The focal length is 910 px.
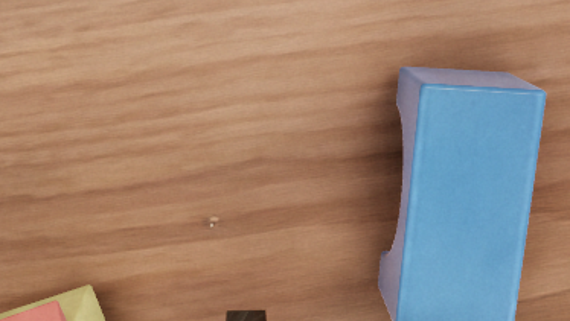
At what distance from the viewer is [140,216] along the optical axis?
9.32 inches

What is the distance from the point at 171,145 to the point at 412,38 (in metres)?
0.067

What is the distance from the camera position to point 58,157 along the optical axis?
0.232 m

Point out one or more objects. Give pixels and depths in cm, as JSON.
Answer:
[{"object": "blue arch", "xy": [430, 289], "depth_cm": 21.4}]

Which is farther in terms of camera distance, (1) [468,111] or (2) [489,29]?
(2) [489,29]

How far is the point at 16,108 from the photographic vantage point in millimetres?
228

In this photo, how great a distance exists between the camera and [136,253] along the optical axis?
9.41 inches

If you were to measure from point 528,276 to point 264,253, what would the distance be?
0.236 ft

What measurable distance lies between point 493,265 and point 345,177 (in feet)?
0.150

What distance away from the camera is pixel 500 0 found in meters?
0.228

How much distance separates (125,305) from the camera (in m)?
0.242

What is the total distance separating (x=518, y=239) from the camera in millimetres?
212

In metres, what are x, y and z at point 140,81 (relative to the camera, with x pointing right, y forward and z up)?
(-0.036, 0.228, 0.020)

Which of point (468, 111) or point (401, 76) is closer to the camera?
point (468, 111)

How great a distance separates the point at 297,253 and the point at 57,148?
2.69 inches

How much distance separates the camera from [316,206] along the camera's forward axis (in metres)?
0.239

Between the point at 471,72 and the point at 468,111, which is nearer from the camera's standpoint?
the point at 468,111

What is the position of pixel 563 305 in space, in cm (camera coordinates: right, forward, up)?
(7.6, 24.9, -4.0)
